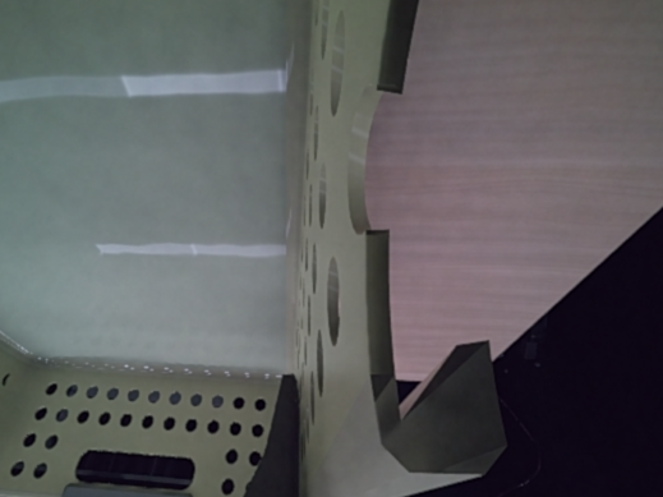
estimated depth of the light green plastic basket located at [143, 143]:
85 mm
range point [544, 68] to the light green plastic basket located at [143, 143]:
145 mm
closer: point [173, 179] or point [544, 68]:
point [173, 179]
depth at point [49, 221]:
105 mm
depth reading for point [123, 323]:
164 mm
depth of point [251, 110]:
80 mm
depth at point [215, 152]:
89 mm
